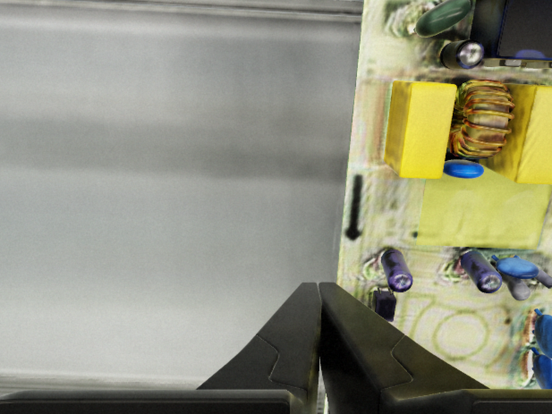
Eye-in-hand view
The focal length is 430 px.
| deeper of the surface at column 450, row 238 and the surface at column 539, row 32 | The surface at column 450, row 238 |
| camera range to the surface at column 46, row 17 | 142 mm |
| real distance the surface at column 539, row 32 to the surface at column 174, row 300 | 147 mm |
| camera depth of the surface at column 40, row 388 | 187 mm |
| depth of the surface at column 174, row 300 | 172 mm |
